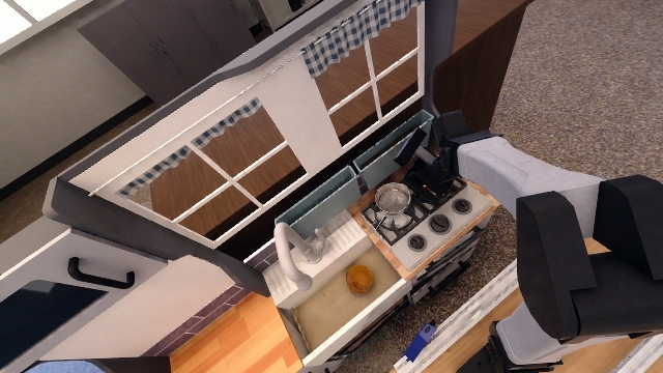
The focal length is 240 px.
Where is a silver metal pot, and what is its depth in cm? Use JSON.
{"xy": [397, 197], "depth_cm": 70.4}
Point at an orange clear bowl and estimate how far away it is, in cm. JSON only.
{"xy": [359, 285], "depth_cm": 72.5}
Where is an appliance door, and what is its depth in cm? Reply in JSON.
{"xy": [78, 277], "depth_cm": 31.7}
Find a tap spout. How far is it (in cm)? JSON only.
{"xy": [297, 278], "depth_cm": 48.5}
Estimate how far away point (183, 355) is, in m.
0.680
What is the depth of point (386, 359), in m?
0.968
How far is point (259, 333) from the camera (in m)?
0.651
